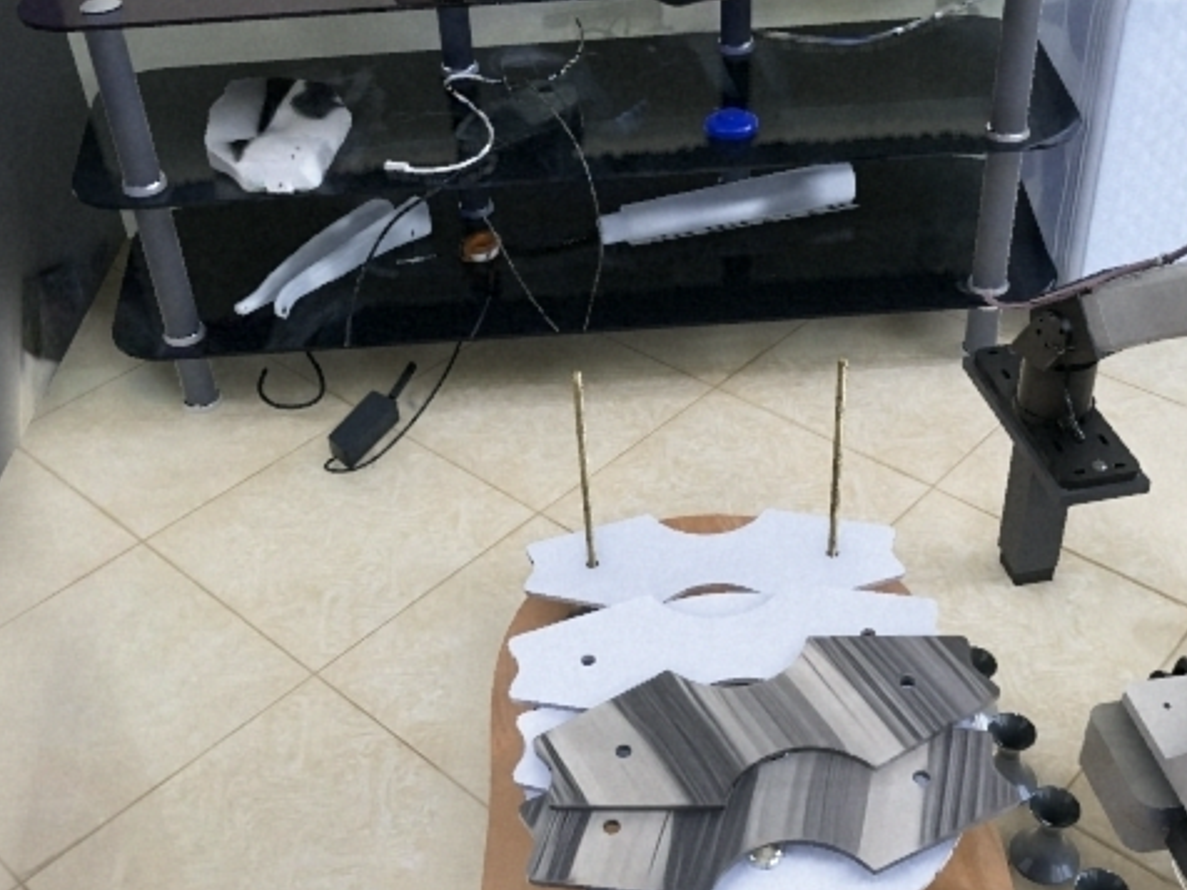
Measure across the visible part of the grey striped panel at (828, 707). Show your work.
Real size: about 28.8 cm
Opposite edges: (551, 774), (979, 671)
Size in pixels = sqrt((979 - 551)^2 + (774 - 671)^2) = 440 px
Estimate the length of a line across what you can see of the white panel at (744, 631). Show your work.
Real size: about 29.2 cm
Opposite edges: (519, 670), (932, 600)
Size in pixels = sqrt((932 - 519)^2 + (670 - 600)^2) = 419 px
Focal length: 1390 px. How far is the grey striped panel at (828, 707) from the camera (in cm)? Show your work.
Distance = focal length * real size / size in pixels = 1390 * 28.8 / 440 = 91.0 cm
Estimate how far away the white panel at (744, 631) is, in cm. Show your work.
Distance = focal length * real size / size in pixels = 1390 * 29.2 / 419 = 96.9 cm
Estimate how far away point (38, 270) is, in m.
1.660
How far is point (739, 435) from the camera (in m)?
1.531
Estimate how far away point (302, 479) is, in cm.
150.7
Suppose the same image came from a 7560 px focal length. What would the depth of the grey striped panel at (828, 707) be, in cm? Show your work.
Distance = focal length * real size / size in pixels = 7560 * 28.8 / 440 = 494.8 cm
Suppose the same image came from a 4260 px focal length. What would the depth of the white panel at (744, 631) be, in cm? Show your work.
Distance = focal length * real size / size in pixels = 4260 * 29.2 / 419 = 296.9 cm
